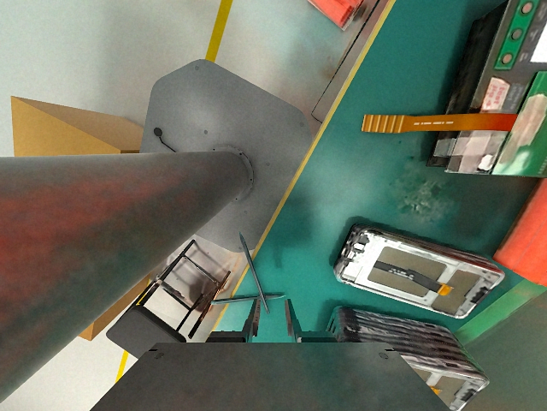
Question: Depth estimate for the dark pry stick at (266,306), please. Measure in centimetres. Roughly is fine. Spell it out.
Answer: twenty-five centimetres

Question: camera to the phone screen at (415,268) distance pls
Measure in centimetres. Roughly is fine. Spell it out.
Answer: nineteen centimetres

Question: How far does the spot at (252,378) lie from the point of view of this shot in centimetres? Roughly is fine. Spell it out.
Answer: eight centimetres

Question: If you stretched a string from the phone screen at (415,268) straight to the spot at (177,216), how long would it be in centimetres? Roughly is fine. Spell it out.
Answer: twenty-nine centimetres

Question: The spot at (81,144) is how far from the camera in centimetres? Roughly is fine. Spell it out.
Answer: fifty-nine centimetres

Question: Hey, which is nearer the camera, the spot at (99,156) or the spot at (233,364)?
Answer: the spot at (233,364)

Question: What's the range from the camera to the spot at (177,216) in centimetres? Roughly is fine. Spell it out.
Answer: twenty-two centimetres

